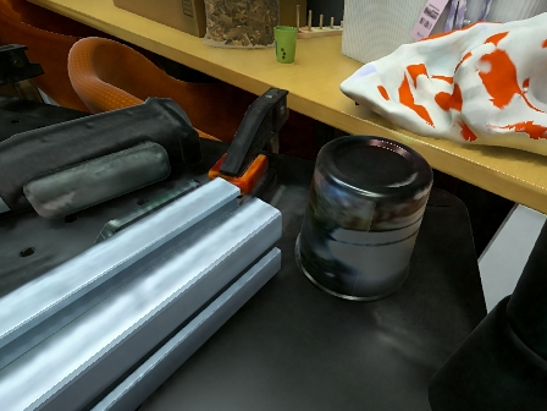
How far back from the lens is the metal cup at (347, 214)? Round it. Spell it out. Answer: twelve centimetres
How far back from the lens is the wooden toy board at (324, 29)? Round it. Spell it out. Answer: eighty-one centimetres
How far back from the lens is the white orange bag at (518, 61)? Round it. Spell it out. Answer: twenty-nine centimetres
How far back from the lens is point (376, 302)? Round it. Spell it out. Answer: fifteen centimetres
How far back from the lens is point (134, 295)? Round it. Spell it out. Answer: ten centimetres
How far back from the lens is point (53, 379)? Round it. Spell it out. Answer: eight centimetres
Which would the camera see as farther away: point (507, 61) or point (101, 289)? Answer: point (507, 61)
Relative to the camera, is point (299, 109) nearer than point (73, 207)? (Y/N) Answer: N
